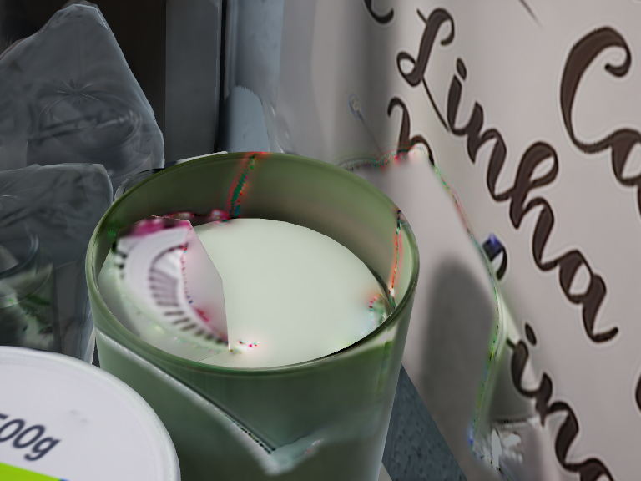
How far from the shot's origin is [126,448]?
370mm

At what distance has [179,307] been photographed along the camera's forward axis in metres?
0.412

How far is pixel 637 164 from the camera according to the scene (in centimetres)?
35.2

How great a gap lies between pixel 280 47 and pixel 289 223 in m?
0.123

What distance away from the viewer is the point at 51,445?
1.210 feet

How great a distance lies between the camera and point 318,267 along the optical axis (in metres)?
0.435

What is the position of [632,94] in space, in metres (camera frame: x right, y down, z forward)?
(0.064, -0.030, 0.348)

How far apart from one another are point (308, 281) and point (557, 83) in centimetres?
8.9

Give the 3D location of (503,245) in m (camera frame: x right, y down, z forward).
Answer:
(0.045, 0.001, 0.422)

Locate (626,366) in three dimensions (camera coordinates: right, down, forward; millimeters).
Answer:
(67, 27, 373)

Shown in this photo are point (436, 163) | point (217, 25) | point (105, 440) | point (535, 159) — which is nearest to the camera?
point (105, 440)

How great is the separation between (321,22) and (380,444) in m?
0.143

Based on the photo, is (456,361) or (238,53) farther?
(238,53)

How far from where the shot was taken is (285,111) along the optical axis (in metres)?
0.567

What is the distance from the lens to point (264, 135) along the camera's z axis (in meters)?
0.606

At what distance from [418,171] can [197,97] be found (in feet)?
0.612

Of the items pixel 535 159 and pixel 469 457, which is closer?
pixel 535 159

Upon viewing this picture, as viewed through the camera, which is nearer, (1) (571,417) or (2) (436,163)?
(1) (571,417)

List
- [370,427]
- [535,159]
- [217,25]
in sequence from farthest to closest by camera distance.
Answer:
[217,25], [370,427], [535,159]

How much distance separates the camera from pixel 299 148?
0.560 m

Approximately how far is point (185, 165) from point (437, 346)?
0.092m

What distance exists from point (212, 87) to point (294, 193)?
0.193m

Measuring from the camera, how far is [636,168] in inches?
13.87
